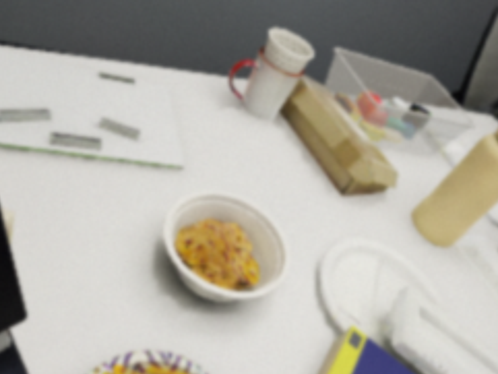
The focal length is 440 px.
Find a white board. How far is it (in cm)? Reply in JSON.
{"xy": [54, 85], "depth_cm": 63.7}
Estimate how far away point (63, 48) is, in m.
1.838
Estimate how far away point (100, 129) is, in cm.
61.7
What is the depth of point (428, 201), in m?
0.800
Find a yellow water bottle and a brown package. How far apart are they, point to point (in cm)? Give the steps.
Yellow water bottle: at (437, 213), depth: about 77.9 cm
Brown package: at (323, 133), depth: about 78.0 cm
Gap in the image plane: about 24.4 cm
Depth gap = 78.0 - 77.9 = 0.1 cm
Total distance = sqrt(gap in the image plane^2 + depth gap^2) = sqrt(24.4^2 + 0.1^2) = 24.4 cm
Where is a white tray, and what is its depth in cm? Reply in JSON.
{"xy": [474, 366], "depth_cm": 58.9}
